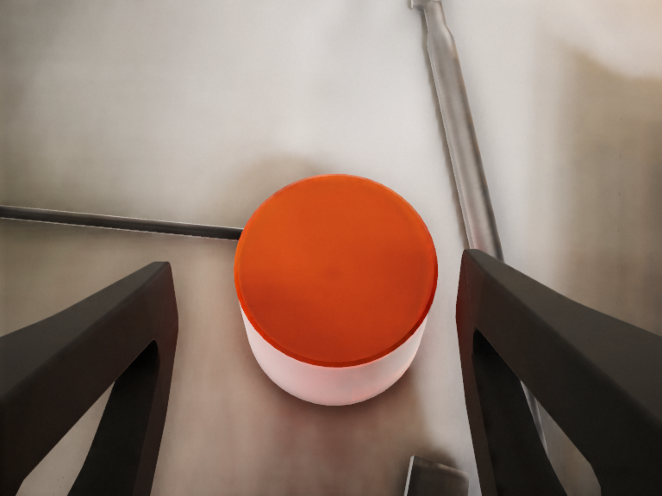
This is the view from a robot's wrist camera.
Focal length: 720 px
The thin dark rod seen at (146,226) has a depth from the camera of 151mm.
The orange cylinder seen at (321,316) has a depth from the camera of 113mm.
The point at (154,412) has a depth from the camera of 112mm.
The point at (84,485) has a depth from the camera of 103mm.
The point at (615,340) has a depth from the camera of 73mm.
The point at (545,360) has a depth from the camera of 79mm.
